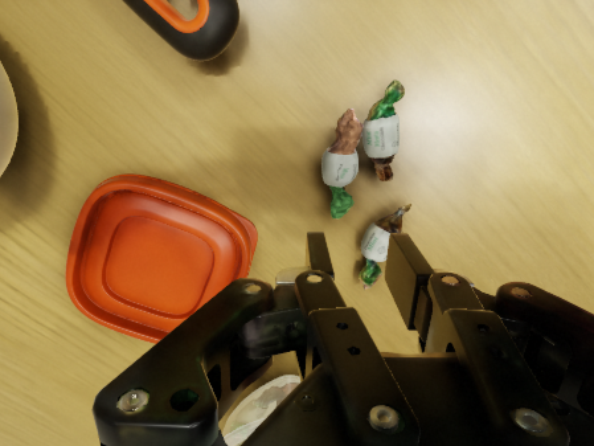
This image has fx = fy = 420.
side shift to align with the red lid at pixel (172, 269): Left by 0.102 m
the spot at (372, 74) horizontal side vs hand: Right
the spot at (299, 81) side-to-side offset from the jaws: Left by 0.020 m
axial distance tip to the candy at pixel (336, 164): 0.079 m
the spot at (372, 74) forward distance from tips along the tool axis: 0.096 m
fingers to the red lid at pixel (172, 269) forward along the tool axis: 0.088 m
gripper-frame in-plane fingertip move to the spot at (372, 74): Right by 0.021 m and up by 0.065 m
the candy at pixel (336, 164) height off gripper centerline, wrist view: Up by 0.018 m
